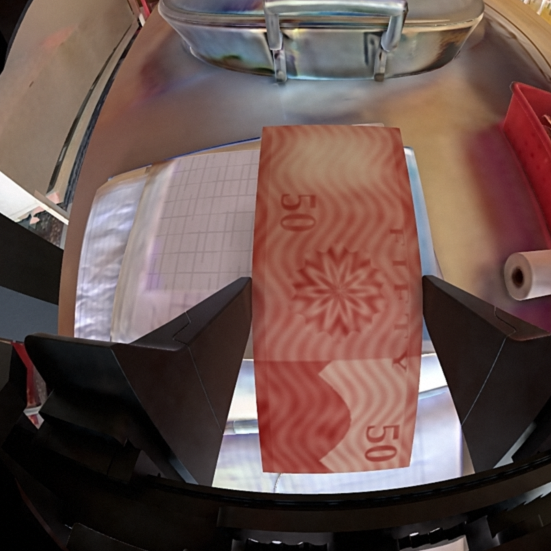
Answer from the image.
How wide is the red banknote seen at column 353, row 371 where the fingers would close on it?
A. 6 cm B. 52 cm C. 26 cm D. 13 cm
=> A. 6 cm
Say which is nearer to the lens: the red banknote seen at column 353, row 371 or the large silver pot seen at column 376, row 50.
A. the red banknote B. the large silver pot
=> A. the red banknote
